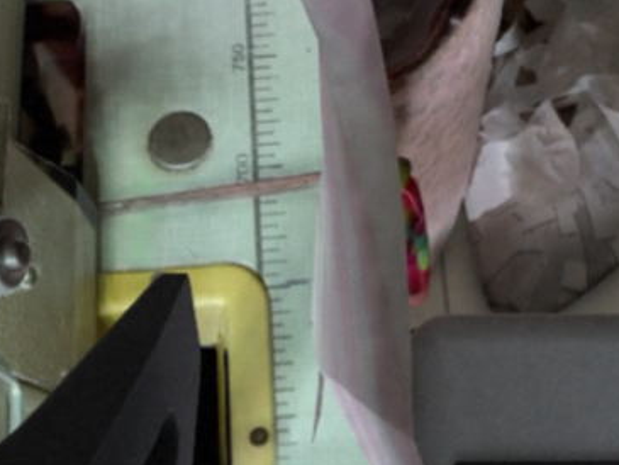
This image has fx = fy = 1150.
What distance separates the point at [17, 223] from the camera (centimetres)? Answer in JSON.
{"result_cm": 20.5}

What distance separates the point at [51, 185] from the camera (centimetres)? Answer in JSON.
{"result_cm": 39.8}

What distance separates the round metal disc near [175, 146] from the camera (centimetres)? Answer in JSON.
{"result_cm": 46.5}

